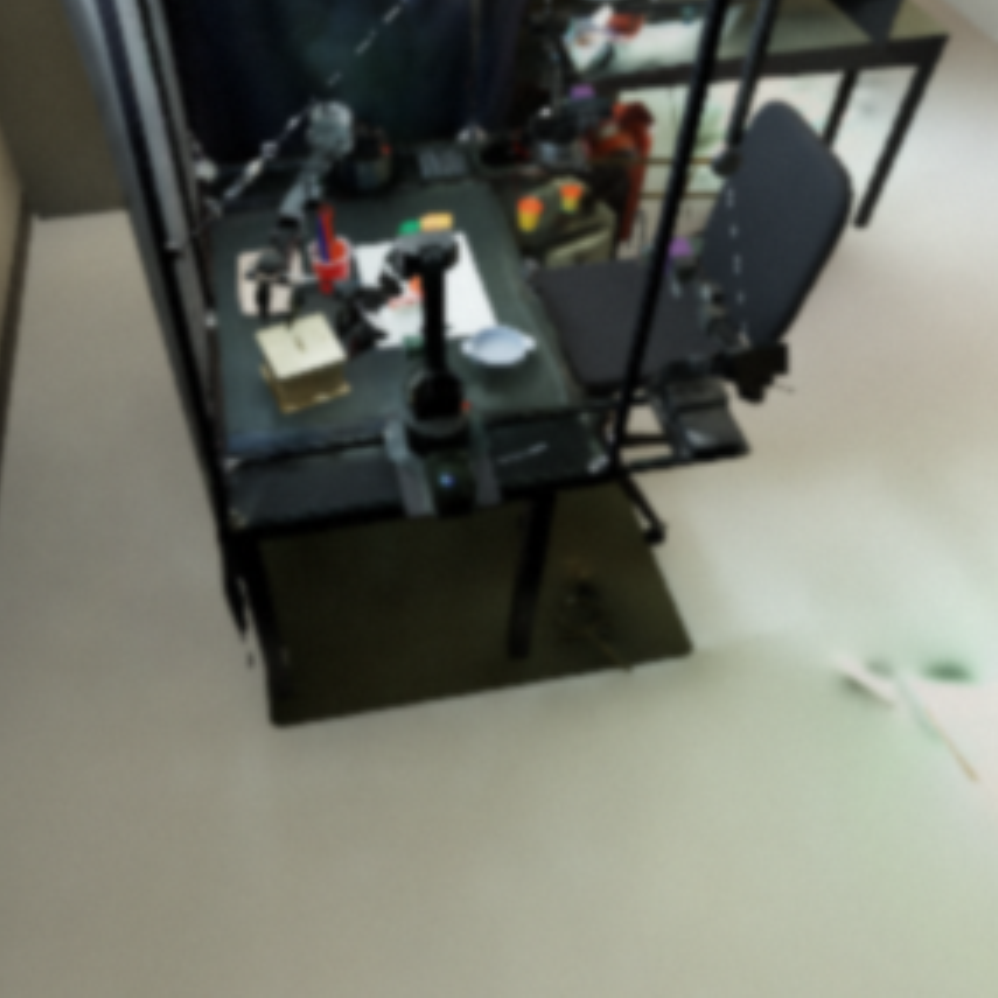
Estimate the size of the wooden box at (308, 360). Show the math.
Real size ≈ 16.4 cm
Endpoints: (266, 375), (342, 349)
Size in pixels = √((342 − 266)² + (375 − 349)²) = 80 px
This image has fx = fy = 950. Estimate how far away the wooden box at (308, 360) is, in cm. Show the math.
Depth = focal length × real size ÷ size in pixels = 950 × 16.4 ÷ 80 = 194.7 cm
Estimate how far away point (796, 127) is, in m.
2.094
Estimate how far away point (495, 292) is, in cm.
223.4
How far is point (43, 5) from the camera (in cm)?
311.2
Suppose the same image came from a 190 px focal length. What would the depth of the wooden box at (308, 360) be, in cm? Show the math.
Depth = focal length × real size ÷ size in pixels = 190 × 16.4 ÷ 80 = 38.9 cm
